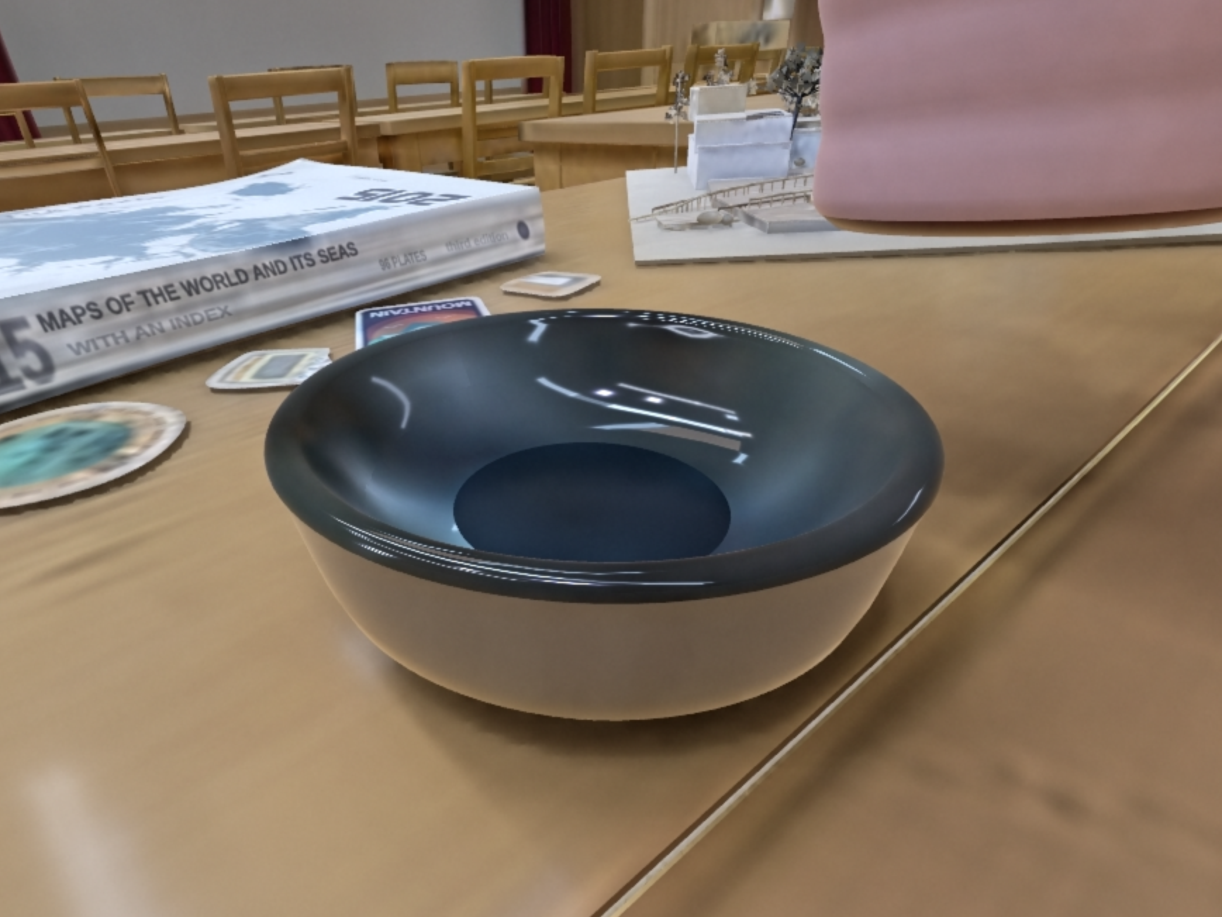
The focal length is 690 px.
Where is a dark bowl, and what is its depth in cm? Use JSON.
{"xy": [441, 497], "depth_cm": 11.3}
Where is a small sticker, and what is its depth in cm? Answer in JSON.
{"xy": [287, 369], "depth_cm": 21.8}
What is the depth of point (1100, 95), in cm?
8.1
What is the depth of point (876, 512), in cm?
7.0
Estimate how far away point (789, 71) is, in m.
0.471
